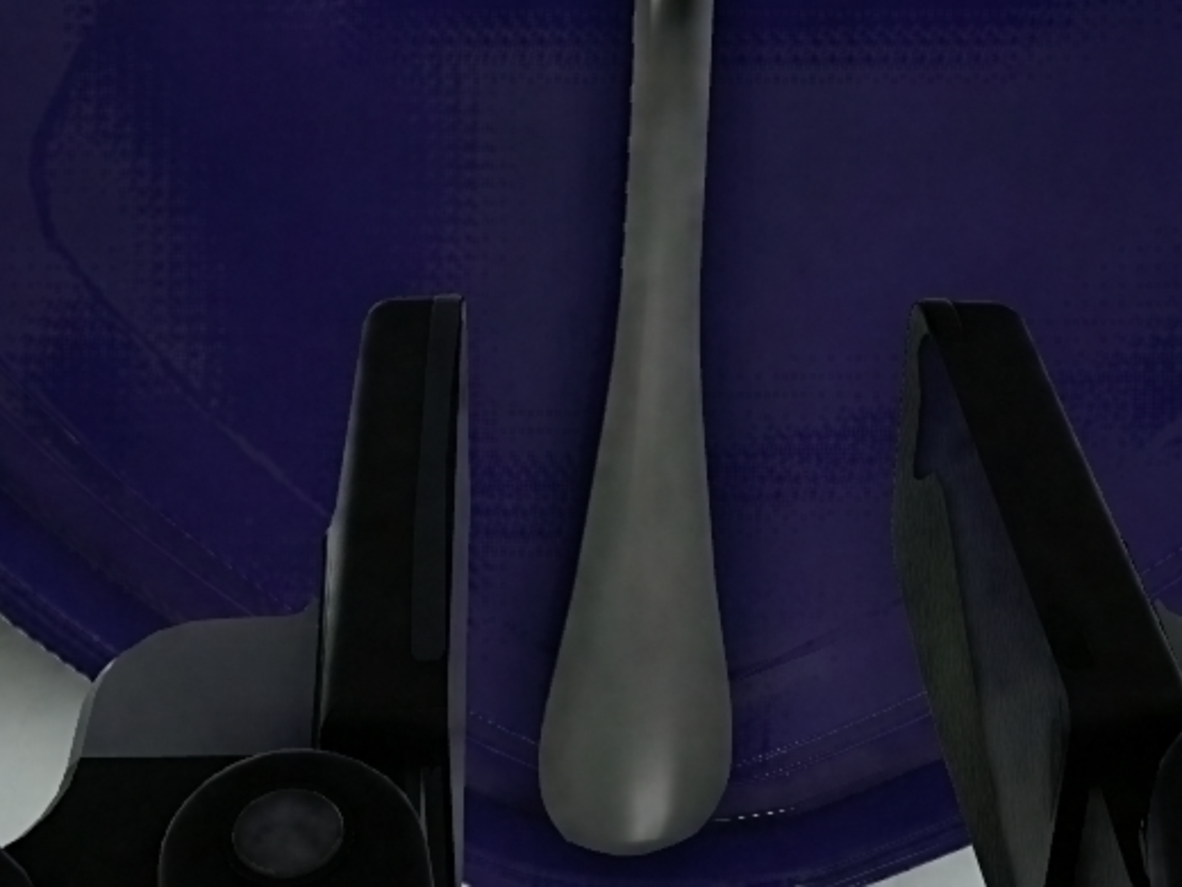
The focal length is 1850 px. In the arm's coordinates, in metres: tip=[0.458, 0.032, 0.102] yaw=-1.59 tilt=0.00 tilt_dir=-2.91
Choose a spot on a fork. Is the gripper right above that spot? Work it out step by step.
Fork: at (658, 767)
Going straight down, the gripper lands at: (693, 177)
Gap right in the image ~ -0.001 m
Gap up in the image ~ -0.076 m
Image right, in the arm's axes = (cos(yaw), sin(yaw)) = (cos(-1.59), sin(-1.59)) = (-0.019, -1.000)
Image up, in the arm's axes = (-sin(yaw), cos(yaw)) = (1.000, -0.019)
Move = gap right * image right + gap up * image up = -0.001 * (-0.019, -1.000) + (-0.076) * (1.000, -0.019) = (-0.076, 0.002) m
New position = tip + move = (0.458, 0.032) + (-0.076, 0.002) = (0.382, 0.034) m
Length of the move = sqrt((-0.076)**2 + 0.002**2) = 0.076 m
Lined up (within 0.02 m)? 0.076 >= 0.02, so no
